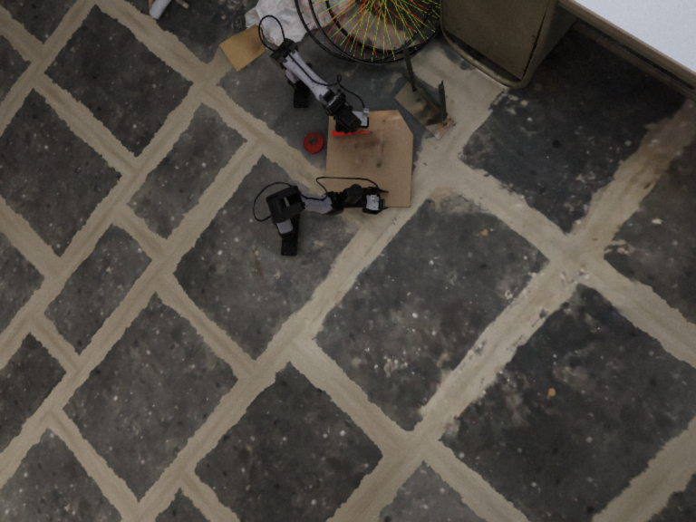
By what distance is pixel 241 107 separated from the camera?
2.176 meters

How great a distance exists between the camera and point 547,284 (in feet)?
5.894

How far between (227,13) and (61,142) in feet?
3.525

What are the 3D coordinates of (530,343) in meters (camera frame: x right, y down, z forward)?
(0.694, 0.315, 1.793)

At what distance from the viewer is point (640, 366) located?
169.9cm

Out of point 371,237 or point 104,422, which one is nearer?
point 371,237

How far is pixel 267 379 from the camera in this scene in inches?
79.98

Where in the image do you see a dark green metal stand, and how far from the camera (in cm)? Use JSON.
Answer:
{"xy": [417, 106], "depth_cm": 197.2}

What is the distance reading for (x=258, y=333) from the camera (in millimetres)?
2059

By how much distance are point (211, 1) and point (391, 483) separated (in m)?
2.318

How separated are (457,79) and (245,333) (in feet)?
4.615

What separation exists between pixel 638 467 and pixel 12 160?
316.2cm

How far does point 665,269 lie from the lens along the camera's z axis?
170.6cm

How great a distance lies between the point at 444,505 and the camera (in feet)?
5.959

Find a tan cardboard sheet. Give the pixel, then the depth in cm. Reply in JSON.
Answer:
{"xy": [244, 49], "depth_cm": 219.4}

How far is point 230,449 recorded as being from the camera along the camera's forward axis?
204.4 cm

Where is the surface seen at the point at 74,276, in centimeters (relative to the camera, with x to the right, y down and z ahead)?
(-134.1, 7.8, 231.5)

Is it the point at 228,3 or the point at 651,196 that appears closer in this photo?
the point at 651,196

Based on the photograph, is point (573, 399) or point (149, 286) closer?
point (573, 399)
